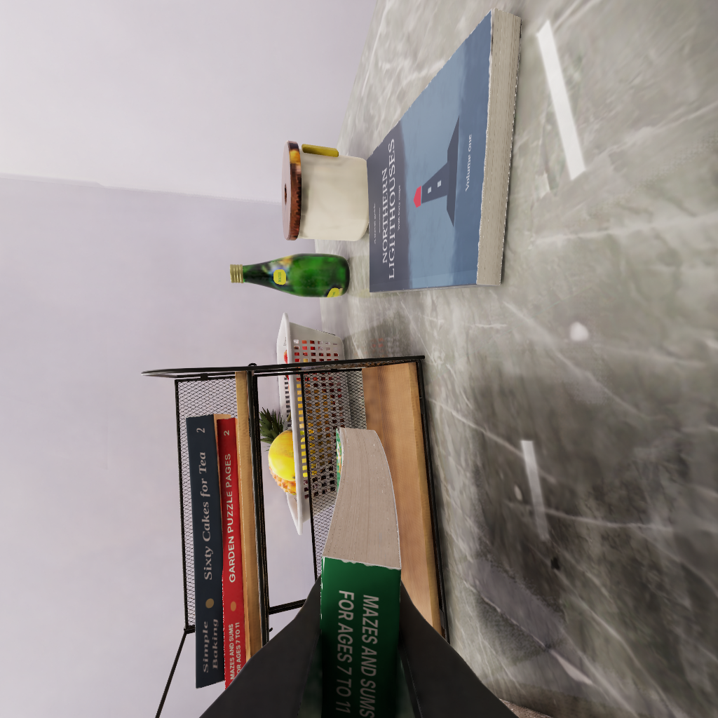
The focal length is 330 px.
[INFO] the green book at column 360, row 609 observed depth: 8.8 cm
[INFO] the blue book at column 424, row 242 z distance from camera: 26.5 cm
[INFO] distance from the wire mesh shelf at column 383, row 404 to the blue book at column 424, row 242: 18.8 cm
[INFO] the green book at column 360, row 609 → the green glass bottle at column 308, row 280 length: 46.4 cm
